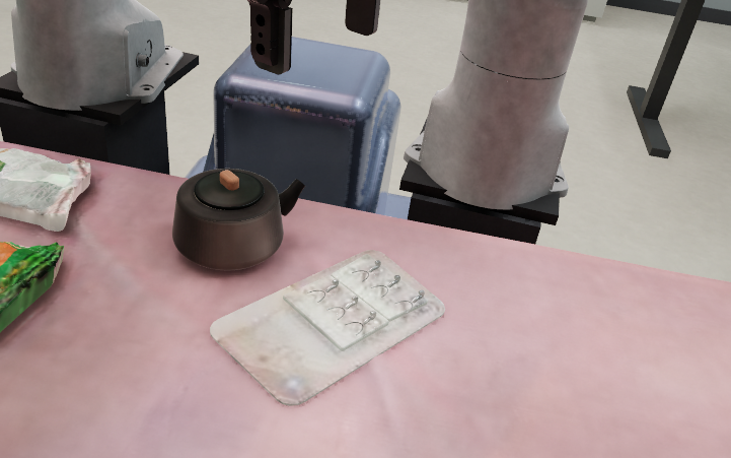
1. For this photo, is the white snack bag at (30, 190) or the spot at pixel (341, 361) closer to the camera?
the spot at pixel (341, 361)
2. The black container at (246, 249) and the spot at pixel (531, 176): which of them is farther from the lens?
the spot at pixel (531, 176)
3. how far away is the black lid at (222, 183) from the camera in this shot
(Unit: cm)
58.5 centimetres
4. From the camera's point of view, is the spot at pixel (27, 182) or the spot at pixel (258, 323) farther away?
the spot at pixel (27, 182)
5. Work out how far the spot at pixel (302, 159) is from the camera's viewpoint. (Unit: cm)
87.7 centimetres
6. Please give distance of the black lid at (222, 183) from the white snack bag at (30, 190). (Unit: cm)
18.2 centimetres
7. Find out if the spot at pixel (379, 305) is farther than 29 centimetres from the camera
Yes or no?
yes
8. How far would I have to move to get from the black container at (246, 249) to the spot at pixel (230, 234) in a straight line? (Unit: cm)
2.1 centimetres
